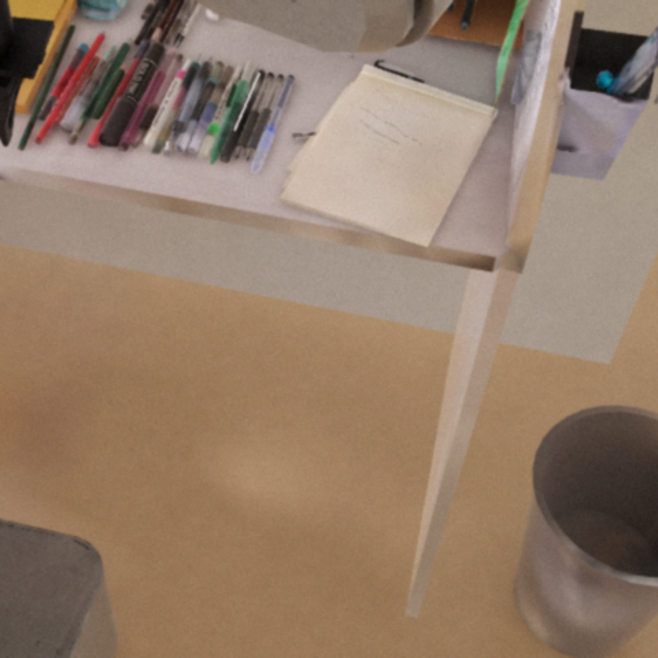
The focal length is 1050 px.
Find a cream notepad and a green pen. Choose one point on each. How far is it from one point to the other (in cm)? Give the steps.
Cream notepad: at (410, 141), depth ≈ 92.9 cm
Green pen: at (233, 103), depth ≈ 94.6 cm
Difference across the image ≈ 16.2 cm
Depth difference = 94.6 - 92.9 = 1.7 cm
Distance = sqrt(difference across the image^2 + depth difference^2) = sqrt(16.2^2 + 1.7^2) = 16.3 cm
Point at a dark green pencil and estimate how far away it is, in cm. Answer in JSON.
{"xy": [23, 144], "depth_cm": 90.8}
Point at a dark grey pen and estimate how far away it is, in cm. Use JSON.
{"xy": [248, 125], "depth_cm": 92.8}
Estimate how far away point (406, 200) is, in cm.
88.0
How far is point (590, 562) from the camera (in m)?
1.169
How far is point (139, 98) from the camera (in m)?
0.950
